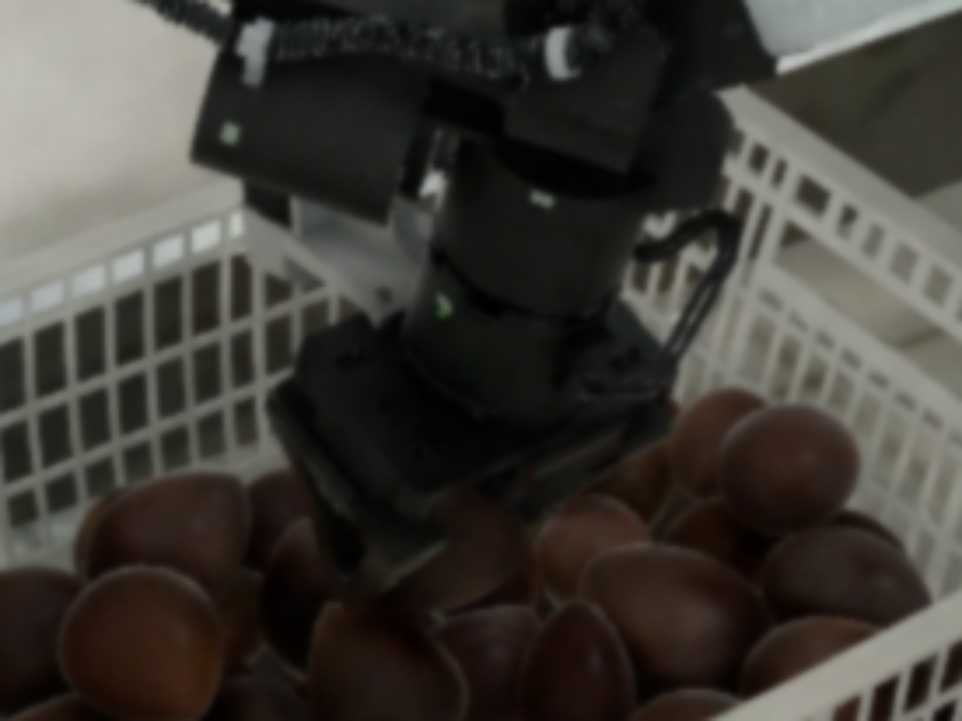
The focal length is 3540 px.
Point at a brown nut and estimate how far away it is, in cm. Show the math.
Location: (757, 470)
Opposite edges: (717, 469), (860, 469)
Size in pixels = 860 - 717 = 143 px
Actual size ~ 4.8 cm
Distance from the camera = focal length * actual size / size in pixels = 3540 * 4.8 / 143 = 118.8 cm
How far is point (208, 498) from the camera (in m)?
1.159
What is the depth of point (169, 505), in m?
1.154
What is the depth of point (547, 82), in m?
0.916
